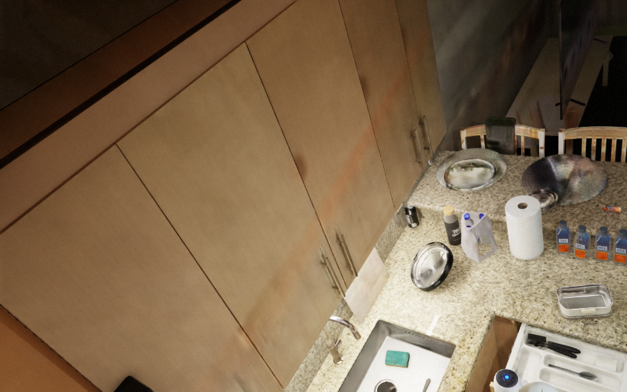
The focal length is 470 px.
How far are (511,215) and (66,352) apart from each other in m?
1.80

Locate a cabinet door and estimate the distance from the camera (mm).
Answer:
(270, 240), 1270 mm

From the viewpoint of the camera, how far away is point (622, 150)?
240.1 centimetres

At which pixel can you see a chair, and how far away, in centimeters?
[496,132], 269.4 centimeters

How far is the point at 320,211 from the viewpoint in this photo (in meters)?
1.44

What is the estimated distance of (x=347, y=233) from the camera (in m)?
1.59

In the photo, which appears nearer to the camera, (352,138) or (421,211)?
(352,138)

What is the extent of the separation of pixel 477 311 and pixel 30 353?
177.0cm

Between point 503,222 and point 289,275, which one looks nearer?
point 289,275

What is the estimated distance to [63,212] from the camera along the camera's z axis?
81.2 cm

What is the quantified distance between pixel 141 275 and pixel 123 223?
0.398ft

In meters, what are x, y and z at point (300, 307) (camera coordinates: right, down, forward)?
(-0.040, 0.340, 1.431)

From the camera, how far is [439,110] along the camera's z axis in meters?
2.08

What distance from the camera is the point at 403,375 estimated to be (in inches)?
83.70

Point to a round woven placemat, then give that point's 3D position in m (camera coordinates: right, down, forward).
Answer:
(574, 169), at (1.319, -0.132, 2.366)

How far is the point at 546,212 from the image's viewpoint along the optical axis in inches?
87.59

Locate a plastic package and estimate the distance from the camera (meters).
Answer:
[473, 230], 2.224 meters

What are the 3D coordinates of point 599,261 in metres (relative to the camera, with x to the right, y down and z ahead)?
(1.265, 0.291, 2.065)

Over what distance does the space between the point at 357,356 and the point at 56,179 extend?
5.387 ft

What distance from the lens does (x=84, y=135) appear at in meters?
0.82

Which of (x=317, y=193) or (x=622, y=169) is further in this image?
(x=622, y=169)
